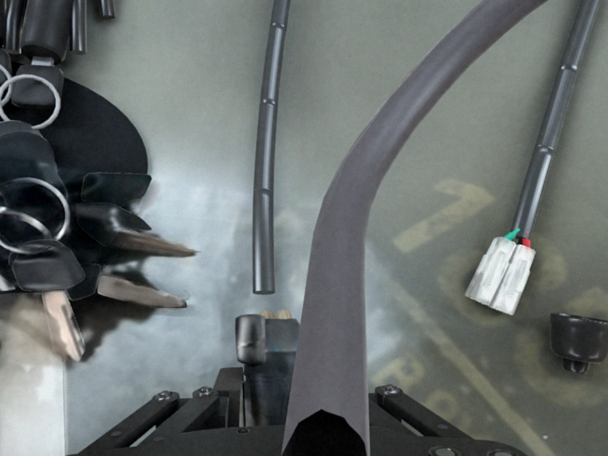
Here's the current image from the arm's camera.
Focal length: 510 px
So how far away from us is the black cap at (574, 339) in this picture?
18.1 centimeters
How much further from the camera does point (50, 75) appear to be than point (224, 371)?
4.3 centimeters
Compute the depth of point (61, 273) in camera coordinates.
17.3 centimeters
